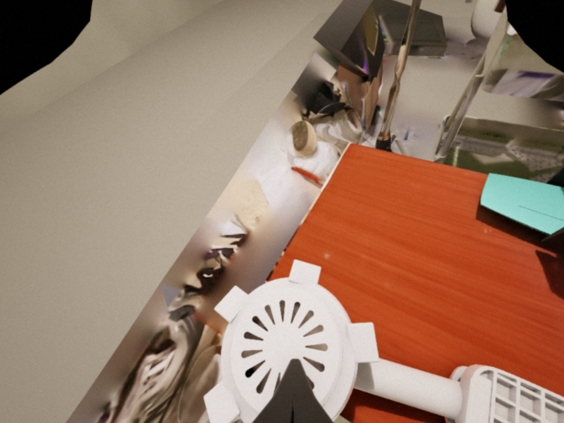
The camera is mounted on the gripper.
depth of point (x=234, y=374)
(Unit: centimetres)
Roughly 12.5 centimetres
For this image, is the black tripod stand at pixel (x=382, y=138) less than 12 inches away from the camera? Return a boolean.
False
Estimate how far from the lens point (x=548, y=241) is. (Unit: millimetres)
Roughly 188 millimetres
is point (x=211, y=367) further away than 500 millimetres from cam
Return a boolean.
False
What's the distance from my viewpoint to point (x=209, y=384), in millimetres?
Roughly 338 millimetres
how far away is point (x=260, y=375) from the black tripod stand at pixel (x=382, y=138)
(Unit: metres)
Roughly 0.682 metres
